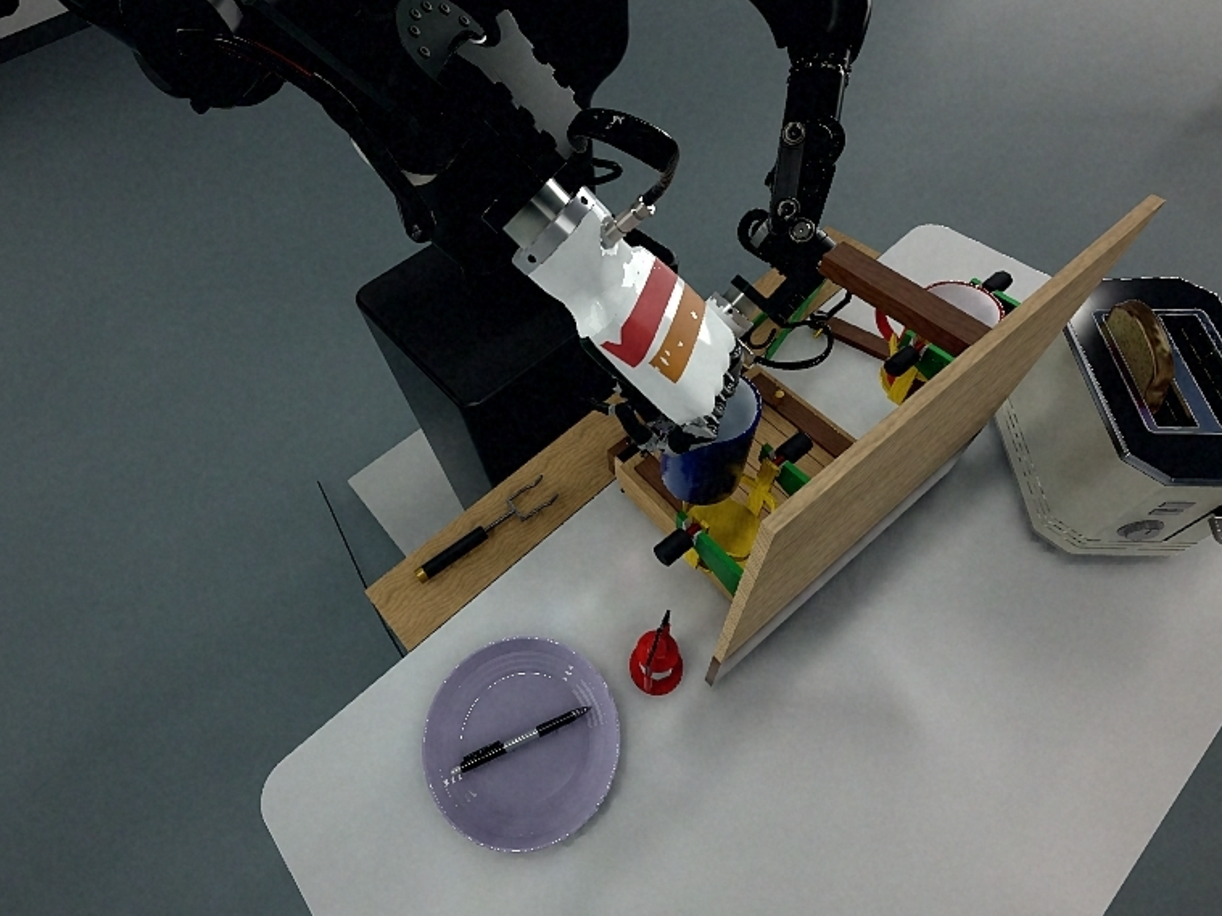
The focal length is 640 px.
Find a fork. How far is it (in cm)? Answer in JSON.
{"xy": [427, 570], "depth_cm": 75.2}
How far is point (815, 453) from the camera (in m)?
0.743
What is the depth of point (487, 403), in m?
0.832
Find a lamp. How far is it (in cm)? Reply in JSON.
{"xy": [656, 668], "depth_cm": 61.5}
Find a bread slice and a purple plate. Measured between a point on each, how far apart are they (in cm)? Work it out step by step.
Bread slice: at (1142, 351), depth ≈ 59.0 cm
Purple plate: at (544, 800), depth ≈ 62.5 cm
Difference in the image plane ≈ 70.1 cm
Depth difference = 62.5 - 59.0 = 3.5 cm
Distance = √(difference in the image plane² + depth difference²) = √(70.1² + 3.5²) = 70.2 cm
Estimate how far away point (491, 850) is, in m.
0.611
